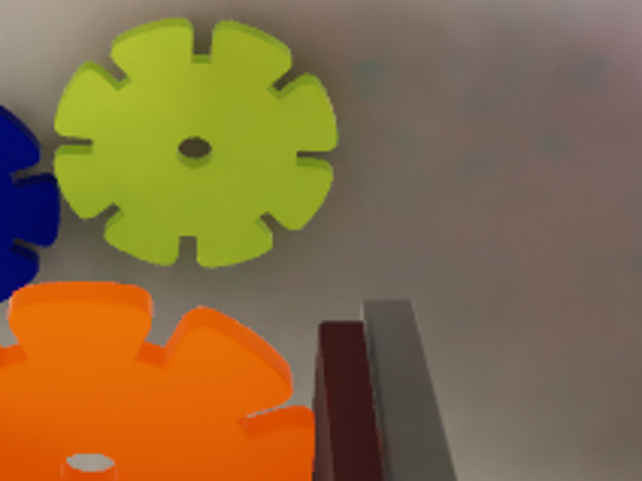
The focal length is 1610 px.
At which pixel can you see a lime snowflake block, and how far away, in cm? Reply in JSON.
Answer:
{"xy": [180, 186], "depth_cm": 18.9}

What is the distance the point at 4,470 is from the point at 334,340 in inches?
1.03

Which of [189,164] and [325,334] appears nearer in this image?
[325,334]

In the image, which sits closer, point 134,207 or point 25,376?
point 25,376

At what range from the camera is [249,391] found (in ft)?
0.36

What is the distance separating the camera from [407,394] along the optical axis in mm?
104

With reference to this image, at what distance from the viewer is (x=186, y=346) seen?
0.11 metres

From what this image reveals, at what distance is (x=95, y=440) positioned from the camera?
0.369ft

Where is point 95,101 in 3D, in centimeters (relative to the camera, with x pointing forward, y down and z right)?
(18.2, -1.6, -2.6)

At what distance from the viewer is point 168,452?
114 millimetres

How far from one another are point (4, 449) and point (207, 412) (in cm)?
1.5

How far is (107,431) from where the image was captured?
4.41 inches

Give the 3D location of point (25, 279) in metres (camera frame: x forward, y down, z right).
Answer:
(0.196, 0.005, -0.036)

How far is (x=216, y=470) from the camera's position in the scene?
11.5cm

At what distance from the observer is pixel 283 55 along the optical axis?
0.590 ft

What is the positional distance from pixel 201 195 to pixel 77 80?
2.1 cm

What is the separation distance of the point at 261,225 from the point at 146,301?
0.09m
